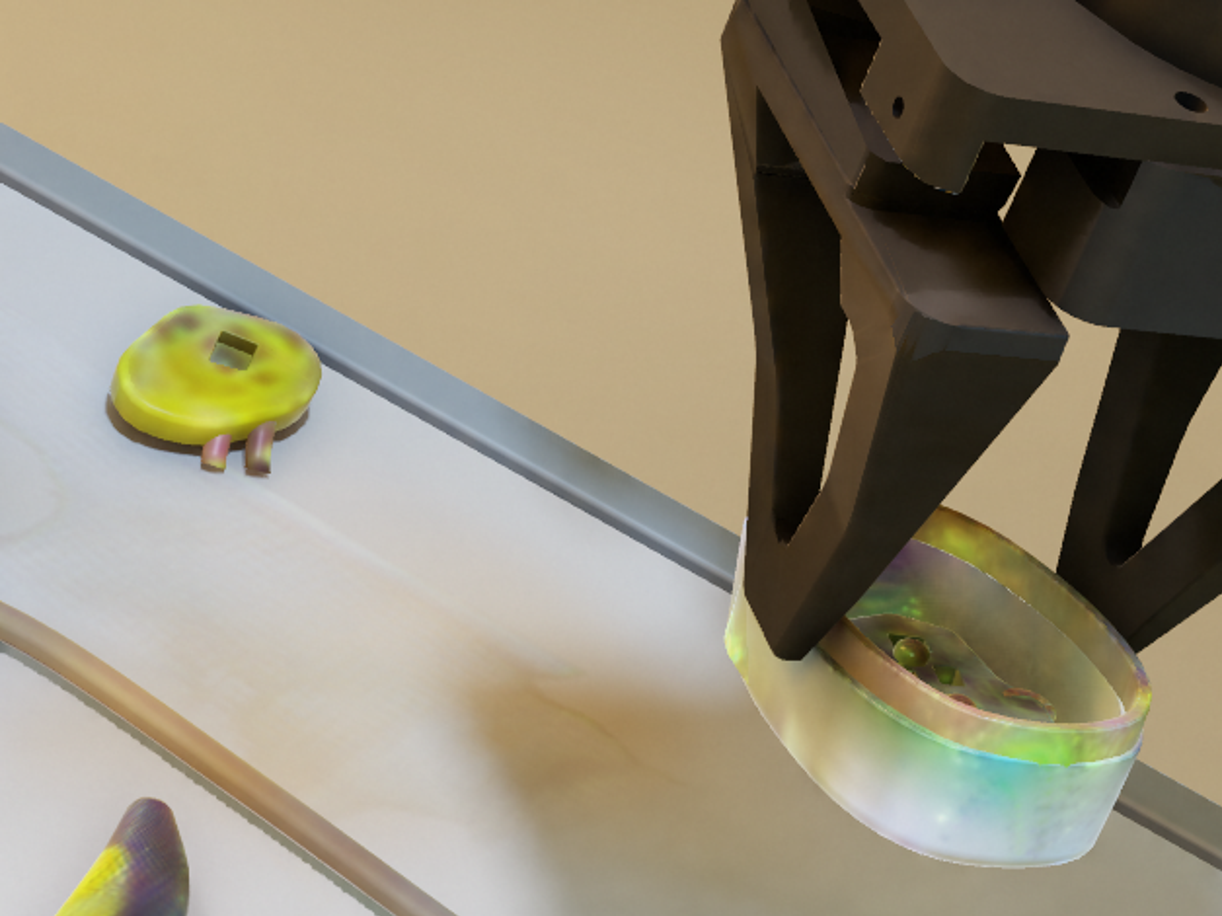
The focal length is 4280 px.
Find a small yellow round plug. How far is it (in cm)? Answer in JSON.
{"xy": [190, 355], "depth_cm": 67.3}
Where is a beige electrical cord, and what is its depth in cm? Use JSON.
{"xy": [49, 653], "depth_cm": 61.2}
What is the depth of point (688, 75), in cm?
244.7
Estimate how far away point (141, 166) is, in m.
2.172
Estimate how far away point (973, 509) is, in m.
2.177
